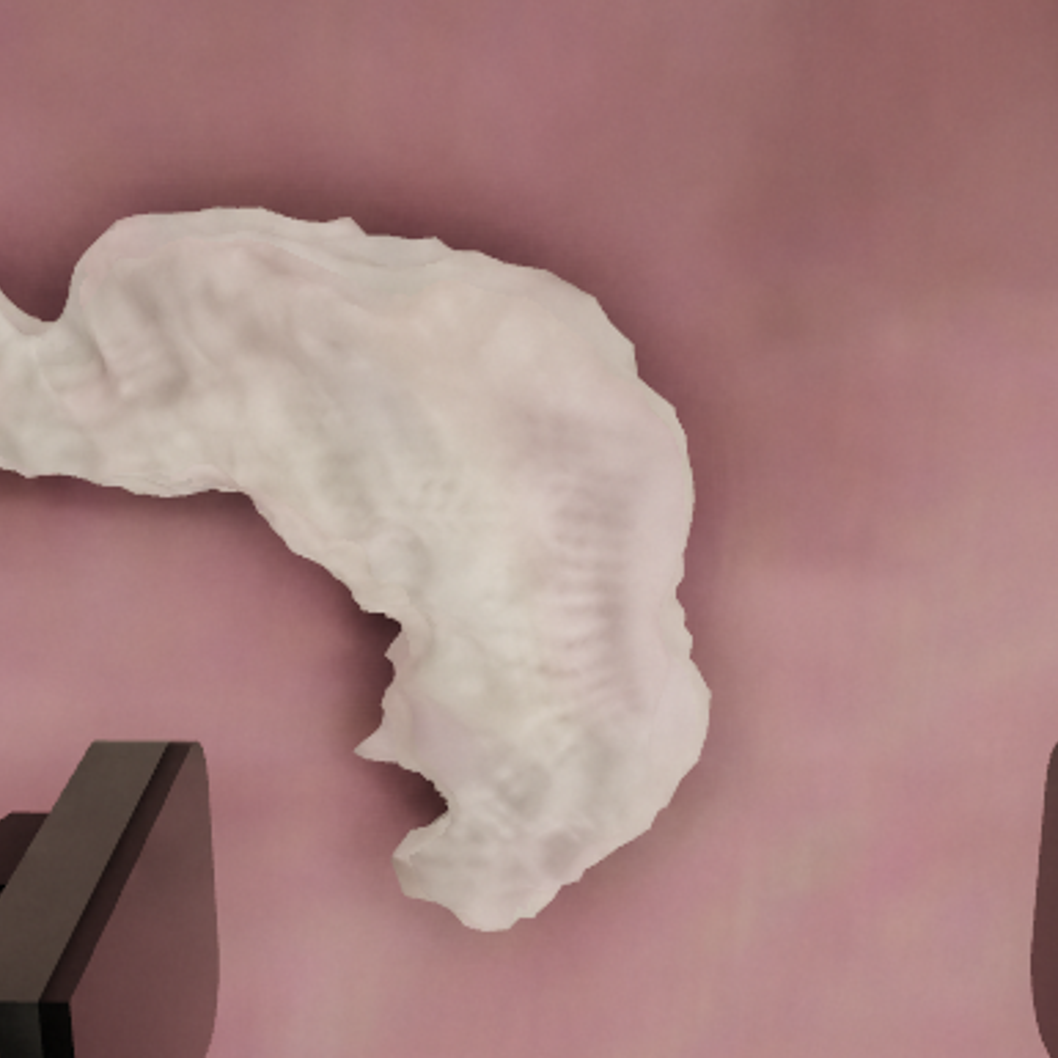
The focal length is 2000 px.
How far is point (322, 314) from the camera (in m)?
0.146
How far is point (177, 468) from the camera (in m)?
0.151
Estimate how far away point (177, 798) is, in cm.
12.5
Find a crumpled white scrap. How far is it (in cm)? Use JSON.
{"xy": [523, 427], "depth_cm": 14.9}
